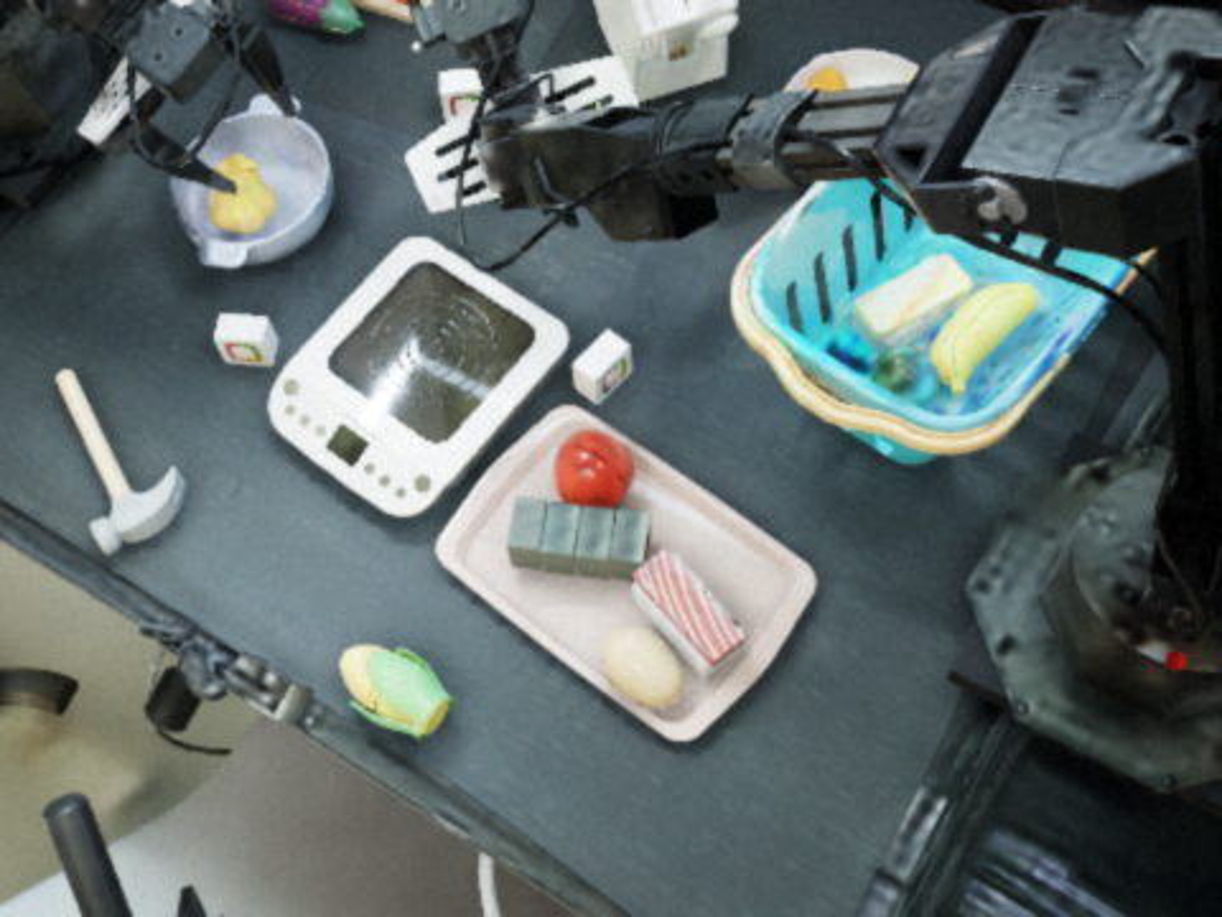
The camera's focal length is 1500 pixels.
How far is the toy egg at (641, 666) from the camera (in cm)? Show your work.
Actual size ≈ 5.8 cm
Edge pixels: (608, 633), (675, 700)
Apparent size = √((675 - 608)² + (700 - 633)²) = 95 px
Depth = focal length · actual size / apparent size = 1500 · 5.8 / 95 = 91.6 cm
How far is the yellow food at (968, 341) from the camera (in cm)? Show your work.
Actual size ≈ 8.5 cm
Edge pixels: (939, 376), (1019, 283)
Apparent size = √((1019 - 939)² + (376 - 283)²) = 123 px
Depth = focal length · actual size / apparent size = 1500 · 8.5 / 123 = 103.7 cm
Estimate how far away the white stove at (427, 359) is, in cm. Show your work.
Actual size ≈ 18.5 cm
Edge pixels: (328, 473), (497, 280)
Apparent size = √((497 - 328)² + (473 - 280)²) = 257 px
Depth = focal length · actual size / apparent size = 1500 · 18.5 / 257 = 108.0 cm
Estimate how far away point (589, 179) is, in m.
0.807
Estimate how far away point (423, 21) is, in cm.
91.7
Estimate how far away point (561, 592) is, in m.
1.000
